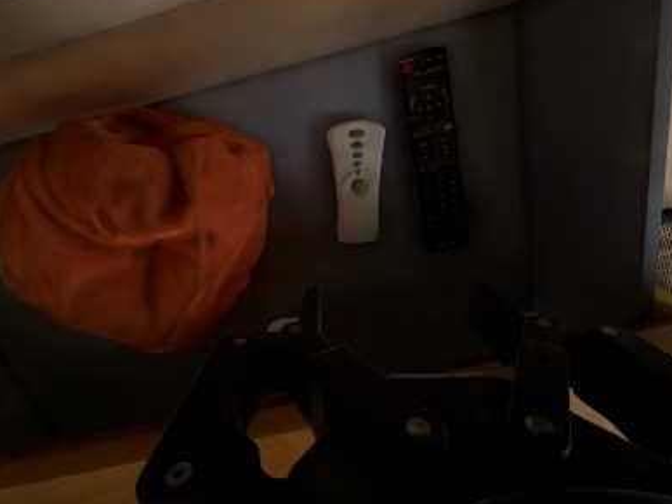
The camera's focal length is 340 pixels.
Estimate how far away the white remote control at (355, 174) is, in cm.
35.6
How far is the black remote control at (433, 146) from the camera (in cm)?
34.7
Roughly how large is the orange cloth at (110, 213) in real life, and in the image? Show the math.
Real span: about 24.4 cm
Edges: (3, 180), (256, 260)
Apparent span = sqrt((256 - 3)^2 + (260 - 180)^2) = 265 px
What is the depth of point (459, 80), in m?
0.36
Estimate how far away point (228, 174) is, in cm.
25.7
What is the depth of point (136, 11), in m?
0.18
